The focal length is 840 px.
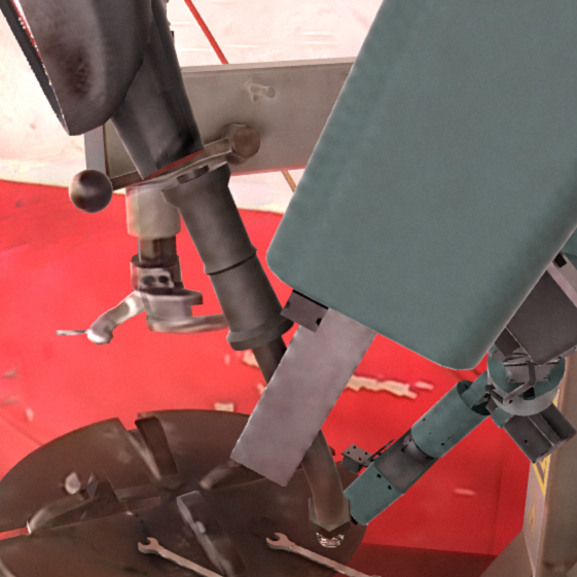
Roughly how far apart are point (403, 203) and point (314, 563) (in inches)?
40.37

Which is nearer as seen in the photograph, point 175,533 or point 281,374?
point 281,374

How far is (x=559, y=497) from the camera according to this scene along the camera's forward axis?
110.4cm

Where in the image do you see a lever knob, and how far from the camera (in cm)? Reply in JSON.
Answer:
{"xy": [83, 190], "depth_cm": 70.3}

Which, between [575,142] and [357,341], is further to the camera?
[357,341]

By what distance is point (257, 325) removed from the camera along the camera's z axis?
0.748 feet

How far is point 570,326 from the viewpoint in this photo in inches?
8.15

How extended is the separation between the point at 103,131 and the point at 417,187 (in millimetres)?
652

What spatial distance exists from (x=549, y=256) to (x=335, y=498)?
0.434ft

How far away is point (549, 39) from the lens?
4.94 inches

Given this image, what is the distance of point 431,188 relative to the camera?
13.7cm

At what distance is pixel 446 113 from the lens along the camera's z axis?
0.132 meters

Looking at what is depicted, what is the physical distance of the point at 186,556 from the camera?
1095mm

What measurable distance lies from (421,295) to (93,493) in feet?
3.591

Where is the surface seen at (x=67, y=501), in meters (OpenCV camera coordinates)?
(-0.312, 0.301, 1.162)

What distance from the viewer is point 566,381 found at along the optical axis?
3.454 feet

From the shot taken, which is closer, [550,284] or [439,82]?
[439,82]

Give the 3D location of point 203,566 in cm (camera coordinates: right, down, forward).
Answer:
(-11.1, 35.9, 107.8)
